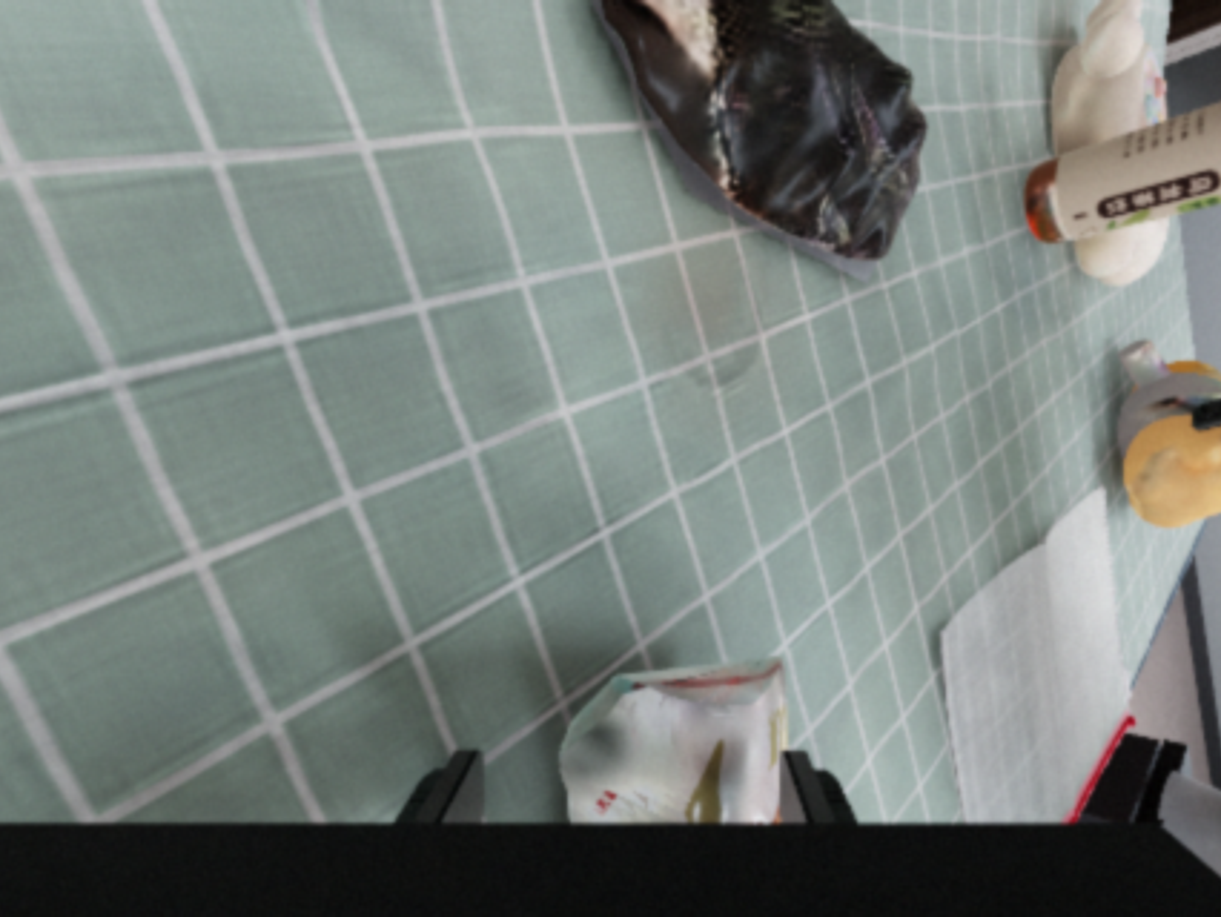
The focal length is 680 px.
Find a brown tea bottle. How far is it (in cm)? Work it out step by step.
Pixel: (1170, 150)
Endpoints: (1160, 123), (1190, 211)
Size in pixels = √((1190 - 1160)² + (211 - 123)²) = 93 px
True size ≈ 6.3 cm
Distance from the camera = focal length × true size / size in pixels = 680 × 6.3 / 93 = 46.1 cm
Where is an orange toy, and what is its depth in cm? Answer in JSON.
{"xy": [1205, 471], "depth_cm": 58.3}
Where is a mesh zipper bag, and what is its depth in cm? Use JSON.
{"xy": [1024, 626], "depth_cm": 50.2}
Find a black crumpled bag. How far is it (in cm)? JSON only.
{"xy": [806, 121], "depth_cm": 29.3}
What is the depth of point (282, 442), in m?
0.181
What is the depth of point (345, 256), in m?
0.193
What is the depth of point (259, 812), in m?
0.175
